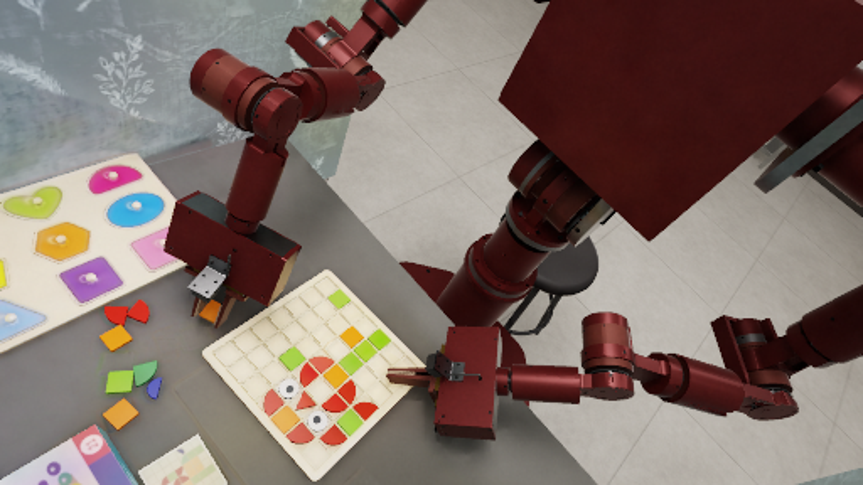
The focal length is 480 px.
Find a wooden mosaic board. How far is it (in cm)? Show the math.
Position in the image: (312, 320)
Endpoints: (260, 313), (372, 427)
Span in pixels = sqrt((372 - 260)^2 + (427 - 313)^2) = 160 px
True span ≈ 22.2 cm
Distance = focal length * true span / span in pixels = 480 * 22.2 / 160 = 66.6 cm
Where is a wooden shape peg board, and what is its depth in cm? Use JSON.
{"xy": [16, 239], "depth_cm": 62.4}
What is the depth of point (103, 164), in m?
0.731
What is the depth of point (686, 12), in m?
0.481
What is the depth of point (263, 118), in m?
0.478
